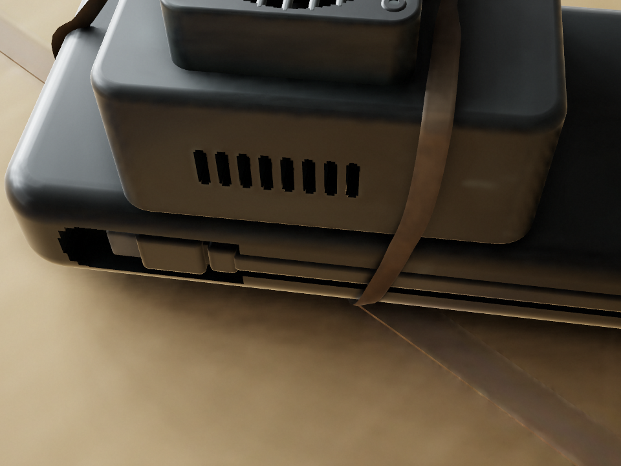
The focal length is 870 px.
Between the spot at pixel (63, 333) and the spot at pixel (236, 4), which is at greater depth? The spot at pixel (63, 333).
The spot at pixel (616, 406) is how far from the camera? No need to be exact. Say it as you would aloud. Seventeen centimetres.
What distance is there between the spot at pixel (610, 316) and the spot at pixel (236, 4)? No need to be exact. Say it as you would aloud. Nine centimetres.
